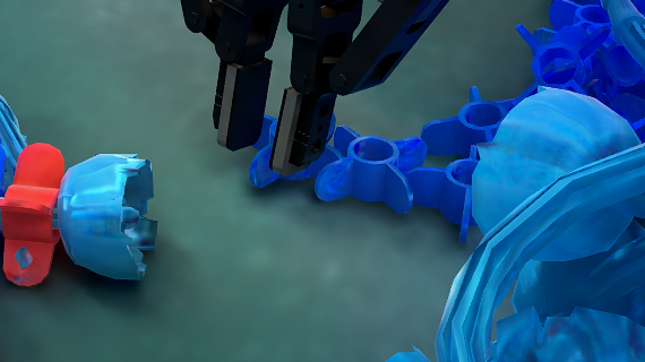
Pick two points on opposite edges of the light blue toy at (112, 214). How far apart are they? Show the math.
Physical size ≈ 4.4 cm
Edge pixels: (109, 276), (115, 161)
Size in the image = sqrt((115 - 109)^2 + (276 - 161)^2) = 115 px
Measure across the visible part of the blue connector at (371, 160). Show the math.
Physical size ≈ 2.9 cm
Edge pixels: (365, 201), (376, 135)
Size in the image = sqrt((376 - 365)^2 + (201 - 135)^2) = 67 px
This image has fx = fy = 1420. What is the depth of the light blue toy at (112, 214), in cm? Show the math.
Distance from the camera = focal length * physical size / size in the image = 1420 * 4.4 / 115 = 54.3 cm
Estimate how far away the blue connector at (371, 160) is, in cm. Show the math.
Distance from the camera = focal length * physical size / size in the image = 1420 * 2.9 / 67 = 61.5 cm
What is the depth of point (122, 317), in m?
0.540
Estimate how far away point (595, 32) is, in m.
0.612
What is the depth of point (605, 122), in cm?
36.4
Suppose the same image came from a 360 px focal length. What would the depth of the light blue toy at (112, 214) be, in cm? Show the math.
Distance from the camera = focal length * physical size / size in the image = 360 * 4.4 / 115 = 13.8 cm
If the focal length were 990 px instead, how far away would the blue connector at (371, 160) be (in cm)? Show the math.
Distance from the camera = focal length * physical size / size in the image = 990 * 2.9 / 67 = 42.9 cm
